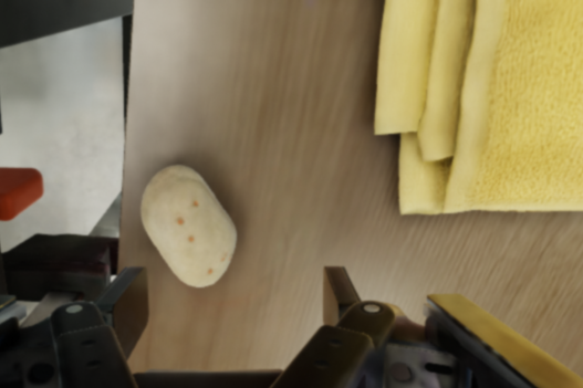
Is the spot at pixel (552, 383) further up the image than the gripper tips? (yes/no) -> No.
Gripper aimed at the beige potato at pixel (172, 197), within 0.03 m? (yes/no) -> No.
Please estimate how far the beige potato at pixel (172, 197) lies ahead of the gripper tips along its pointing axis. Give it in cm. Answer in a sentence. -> In the gripper's forward direction, the gap from the tips to the beige potato at pixel (172, 197) measures 4 cm.
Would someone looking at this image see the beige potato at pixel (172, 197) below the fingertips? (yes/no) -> No.
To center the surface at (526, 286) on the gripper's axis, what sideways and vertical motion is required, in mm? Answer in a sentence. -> The alignment correction needed for the surface at (526, 286) in gripper coordinates is 157 mm right and 32 mm down.
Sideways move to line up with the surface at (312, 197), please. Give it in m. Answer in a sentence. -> The lateral shift required before the jaws line up with the surface at (312, 197) is 0.03 m right.
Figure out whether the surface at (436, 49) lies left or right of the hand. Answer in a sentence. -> In this image, the surface at (436, 49) sits on the gripper's right.
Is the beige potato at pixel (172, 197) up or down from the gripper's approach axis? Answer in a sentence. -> In the gripper's own frame, the vertical direction toward the beige potato at pixel (172, 197) is up.
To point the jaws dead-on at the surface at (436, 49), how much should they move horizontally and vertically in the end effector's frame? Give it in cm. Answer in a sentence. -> Aligning the claw with the surface at (436, 49) in the end effector's frame takes 8 cm right and 9 cm up.
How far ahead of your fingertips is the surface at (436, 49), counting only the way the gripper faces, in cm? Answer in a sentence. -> The approach-axis offset between the TCP and the surface at (436, 49) is 4 cm.
